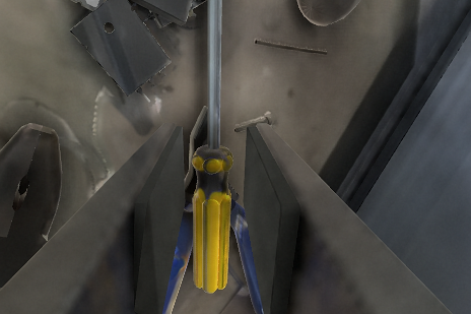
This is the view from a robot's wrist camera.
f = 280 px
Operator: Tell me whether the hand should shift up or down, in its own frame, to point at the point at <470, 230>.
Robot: down
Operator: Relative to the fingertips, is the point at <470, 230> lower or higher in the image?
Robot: lower
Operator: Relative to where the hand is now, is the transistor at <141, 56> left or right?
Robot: left
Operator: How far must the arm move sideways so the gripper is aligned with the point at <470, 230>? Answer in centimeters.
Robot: 10.8 cm right
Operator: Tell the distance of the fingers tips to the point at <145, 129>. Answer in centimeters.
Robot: 3.4 cm
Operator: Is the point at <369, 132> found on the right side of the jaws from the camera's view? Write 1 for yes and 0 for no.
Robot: 1
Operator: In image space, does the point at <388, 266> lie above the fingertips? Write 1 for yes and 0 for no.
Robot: 0
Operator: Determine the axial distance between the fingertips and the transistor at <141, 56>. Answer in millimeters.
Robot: 12 mm
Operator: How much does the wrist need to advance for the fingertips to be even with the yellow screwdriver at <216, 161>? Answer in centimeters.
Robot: 0.8 cm
